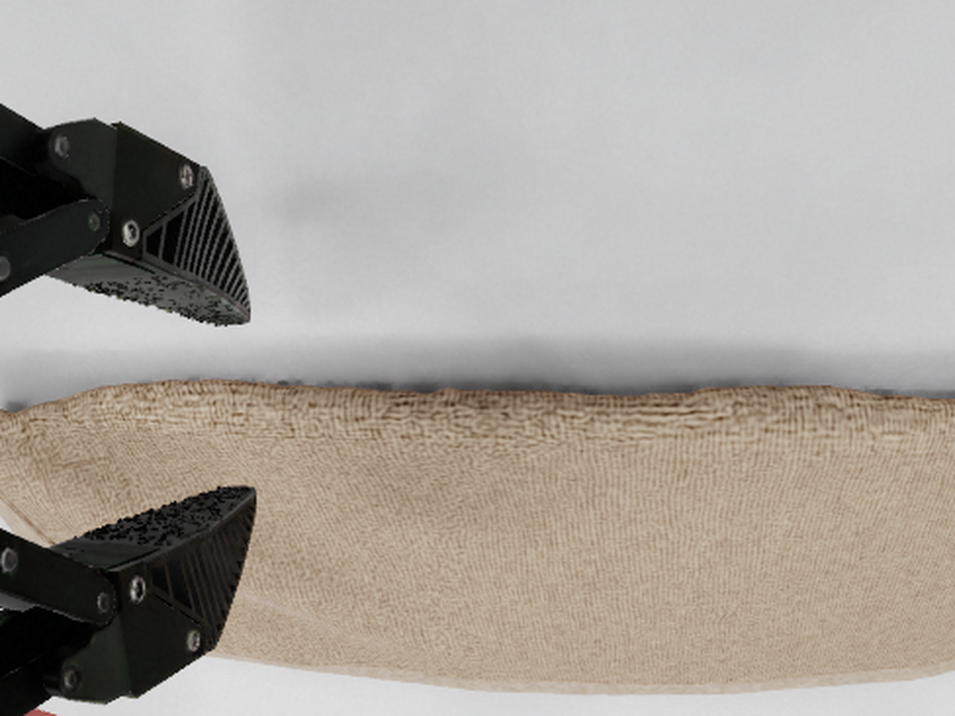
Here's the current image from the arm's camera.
<question>Left/right offset of pixel (2, 300) with respect to the end effector in cm?</question>
<answer>Left: 10.8 centimeters.</answer>
<question>In its own camera frame, must the tool tip rise or drop to point straight at pixel (2, 300)?</question>
<answer>Up.</answer>
<question>Can you see if pixel (817, 544) is left of the fingertips? Answer yes or no.</question>
<answer>No.</answer>
<question>How far above or below the gripper's pointing line does pixel (817, 544) sit in the in-hand camera in cm?</question>
<answer>Down: 4.9 centimeters.</answer>
